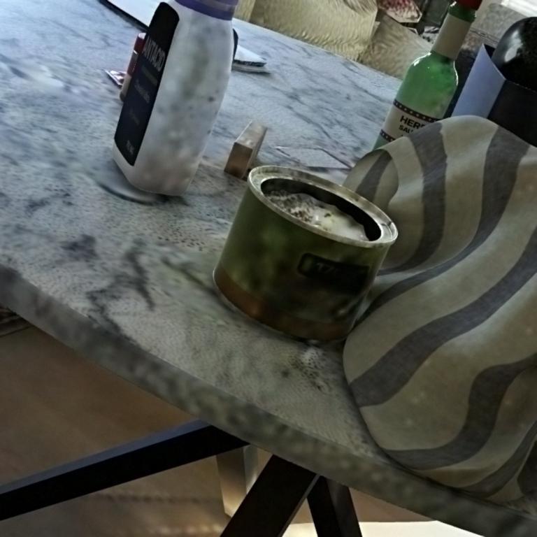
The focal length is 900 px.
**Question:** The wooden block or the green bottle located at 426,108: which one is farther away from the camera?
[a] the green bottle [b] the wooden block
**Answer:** a

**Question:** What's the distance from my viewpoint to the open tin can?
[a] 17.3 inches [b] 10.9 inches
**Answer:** a

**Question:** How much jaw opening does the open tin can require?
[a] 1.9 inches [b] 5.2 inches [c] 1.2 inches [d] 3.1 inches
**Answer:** d

